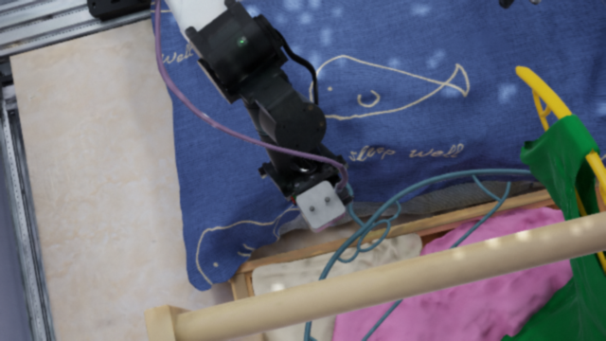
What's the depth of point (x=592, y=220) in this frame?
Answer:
Around 614 mm.
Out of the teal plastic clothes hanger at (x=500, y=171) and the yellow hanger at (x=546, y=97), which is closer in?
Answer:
The yellow hanger is nearer.
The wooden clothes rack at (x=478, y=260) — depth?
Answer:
I'd say 611 mm.
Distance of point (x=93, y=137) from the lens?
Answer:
Its depth is about 1277 mm.
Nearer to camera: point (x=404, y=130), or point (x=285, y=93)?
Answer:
It's point (x=285, y=93).
